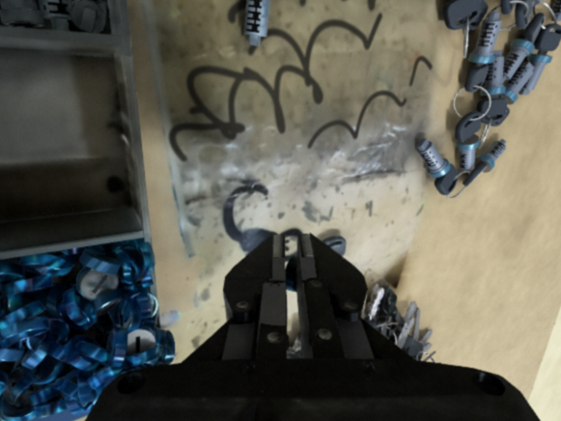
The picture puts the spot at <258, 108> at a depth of 216 millimeters.
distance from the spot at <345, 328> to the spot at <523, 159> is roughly 355 millimeters
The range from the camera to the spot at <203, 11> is 185 millimeters.
